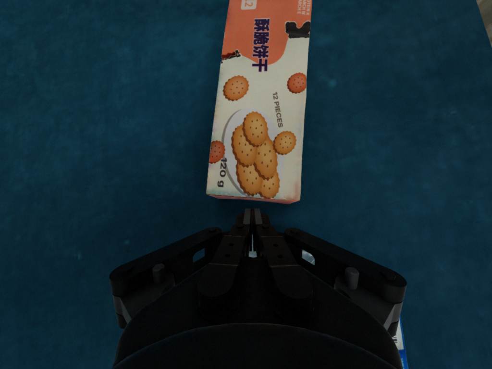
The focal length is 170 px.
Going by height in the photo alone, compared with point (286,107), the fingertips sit lower.
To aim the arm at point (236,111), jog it 1.6 cm left and 10.1 cm up.
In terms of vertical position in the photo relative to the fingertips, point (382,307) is further down.
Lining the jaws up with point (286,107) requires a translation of 3.2 cm right and 10.4 cm up.
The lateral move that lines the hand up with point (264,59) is 1.1 cm right.
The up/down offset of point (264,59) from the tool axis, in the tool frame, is 15.3 cm up.
